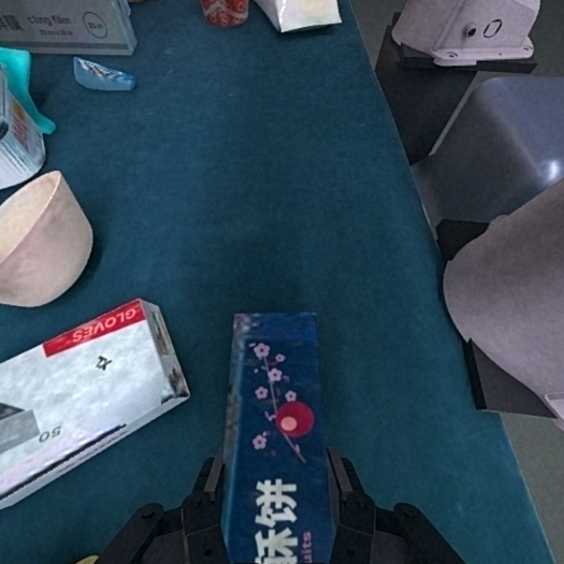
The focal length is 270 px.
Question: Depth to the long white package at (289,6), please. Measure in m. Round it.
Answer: The long white package at (289,6) has a depth from the camera of 0.43 m.

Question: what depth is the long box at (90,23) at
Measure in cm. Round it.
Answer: The long box at (90,23) is at a depth of 39 cm.

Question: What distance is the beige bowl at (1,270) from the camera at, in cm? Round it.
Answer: Looking through the camera, the beige bowl at (1,270) is about 17 cm away.

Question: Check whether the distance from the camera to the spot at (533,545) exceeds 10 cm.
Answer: Yes

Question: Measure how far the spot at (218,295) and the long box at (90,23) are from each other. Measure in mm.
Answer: The long box at (90,23) lies at a distance from the spot at (218,295) of about 500 mm.

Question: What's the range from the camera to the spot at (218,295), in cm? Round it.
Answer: Seen from the camera, the spot at (218,295) lies at a depth of 25 cm.

